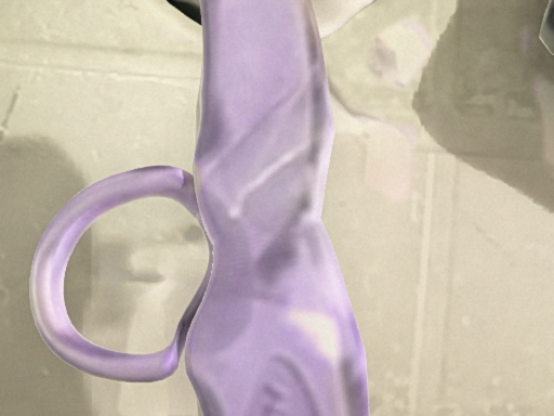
**Is the purple thread snips seen at (249, 330) less than 20 centimetres out from the lens? (Y/N)**
Y.

**Is point (208, 231) less than 16 centimetres out from the lens? (Y/N)**
Y.

**Is point (245, 155) less than 20 centimetres out from the lens? (Y/N)**
Y.

**Is point (119, 365) less than 7 centimetres out from the lens? (Y/N)**
N.

**Is point (297, 306) less than 20 centimetres out from the lens? (Y/N)**
Y.

**Is point (220, 360) less than 15 centimetres out from the lens? (Y/N)**
Y.

**Is point (304, 17) nearer than 6 centimetres to the camera or not? (Y/N)**
N.

**Depth estimate for point (348, 350), please.**
9.7 centimetres.

